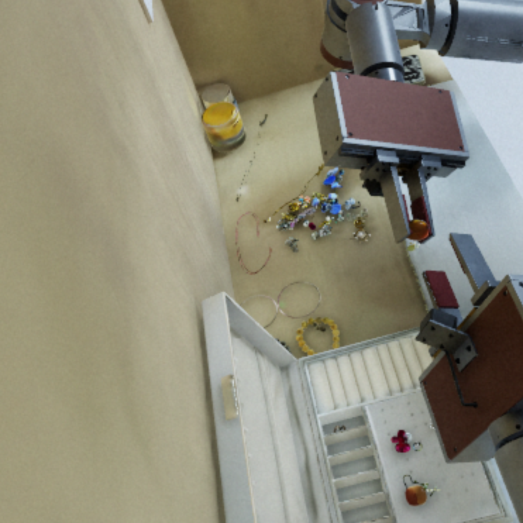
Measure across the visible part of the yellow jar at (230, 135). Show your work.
Real span ≈ 6.2 cm
Endpoints: (211, 144), (245, 129)
Apparent span = √((245 − 211)² + (144 − 129)²) = 37 px
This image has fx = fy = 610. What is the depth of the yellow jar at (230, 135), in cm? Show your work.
Distance = focal length × real span / apparent span = 610 × 6.2 / 37 = 102.2 cm
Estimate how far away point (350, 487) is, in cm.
65.2
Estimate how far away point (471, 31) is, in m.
0.723
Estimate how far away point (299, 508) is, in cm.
60.4
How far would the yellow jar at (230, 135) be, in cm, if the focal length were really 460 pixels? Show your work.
Distance = focal length × real span / apparent span = 460 × 6.2 / 37 = 77.1 cm
